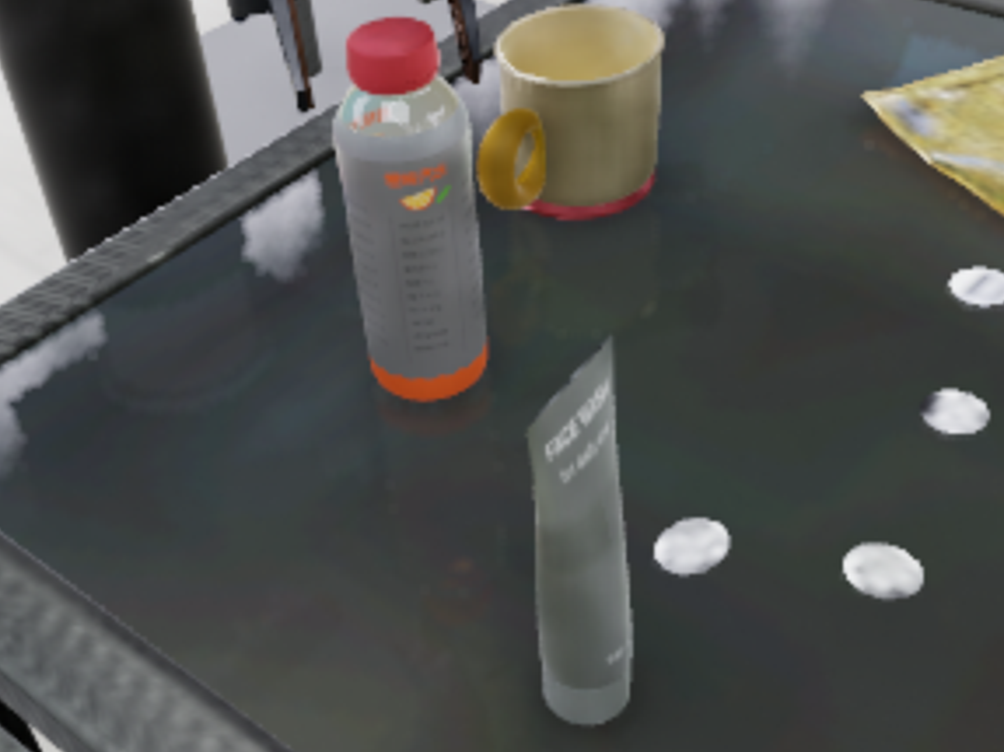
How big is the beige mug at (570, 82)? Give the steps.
Physical size ~ 11.9 cm
Edges: (564, 206), (575, 3)
Size in the image = sqrt((575 - 564)**2 + (206 - 3)**2) = 203 px
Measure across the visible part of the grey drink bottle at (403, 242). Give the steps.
Physical size ~ 5.7 cm
Edges: (353, 249), (478, 233)
Size in the image = sqrt((478 - 353)**2 + (249 - 233)**2) = 126 px
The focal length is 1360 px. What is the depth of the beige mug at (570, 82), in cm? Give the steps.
Distance from the camera = focal length * physical size / size in the image = 1360 * 11.9 / 203 = 79.7 cm
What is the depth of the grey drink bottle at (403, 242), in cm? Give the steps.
Distance from the camera = focal length * physical size / size in the image = 1360 * 5.7 / 126 = 61.5 cm
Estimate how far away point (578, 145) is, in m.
0.74
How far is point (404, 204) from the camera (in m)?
0.58
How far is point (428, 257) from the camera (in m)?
0.60
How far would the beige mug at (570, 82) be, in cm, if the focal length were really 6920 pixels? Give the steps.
Distance from the camera = focal length * physical size / size in the image = 6920 * 11.9 / 203 = 405.7 cm
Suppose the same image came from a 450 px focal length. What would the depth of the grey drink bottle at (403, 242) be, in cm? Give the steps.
Distance from the camera = focal length * physical size / size in the image = 450 * 5.7 / 126 = 20.4 cm
